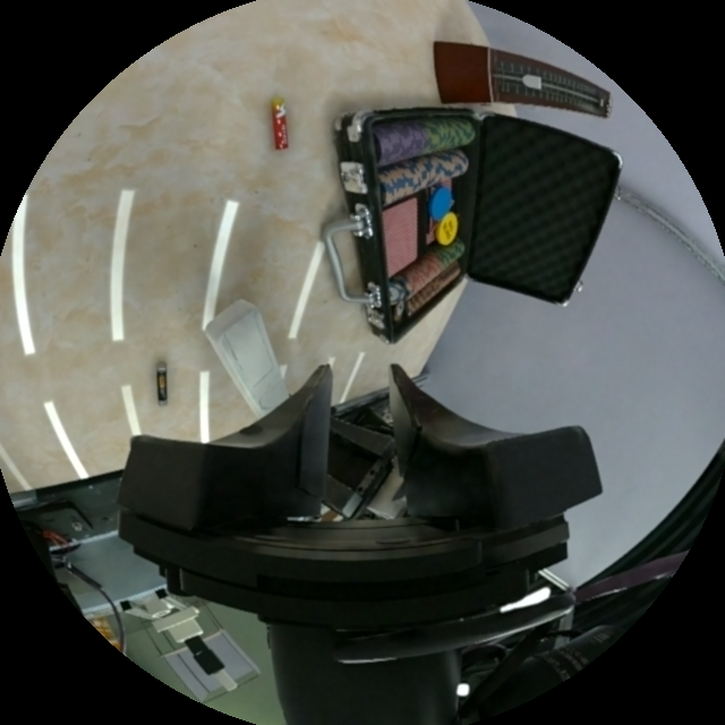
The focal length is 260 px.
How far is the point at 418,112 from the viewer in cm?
15.0

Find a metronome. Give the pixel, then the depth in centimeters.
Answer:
(463, 86), 15.8 centimeters

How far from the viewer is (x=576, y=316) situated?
47.9 cm

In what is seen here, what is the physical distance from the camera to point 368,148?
155mm

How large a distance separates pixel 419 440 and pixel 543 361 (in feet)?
2.110

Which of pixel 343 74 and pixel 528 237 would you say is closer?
pixel 343 74

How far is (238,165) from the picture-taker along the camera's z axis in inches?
5.26

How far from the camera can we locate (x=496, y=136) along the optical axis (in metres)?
0.221

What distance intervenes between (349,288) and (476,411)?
1.818 feet

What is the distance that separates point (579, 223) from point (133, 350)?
1.831 feet

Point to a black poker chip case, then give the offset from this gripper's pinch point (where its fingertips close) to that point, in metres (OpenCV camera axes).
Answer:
(543, 209), offset (0.271, -0.227, 0.134)

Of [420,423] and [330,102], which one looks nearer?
[420,423]

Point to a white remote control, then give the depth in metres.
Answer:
(262, 402), 0.207 metres

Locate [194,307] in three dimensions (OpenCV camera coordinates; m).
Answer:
(-0.135, -0.044, 0.176)

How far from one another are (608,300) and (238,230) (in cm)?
73.4

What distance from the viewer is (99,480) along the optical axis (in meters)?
0.153

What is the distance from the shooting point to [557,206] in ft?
0.840

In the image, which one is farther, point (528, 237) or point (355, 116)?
point (528, 237)

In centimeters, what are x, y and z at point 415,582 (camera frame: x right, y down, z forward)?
(0.6, 2.7, 2.3)

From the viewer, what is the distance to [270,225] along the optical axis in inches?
7.27
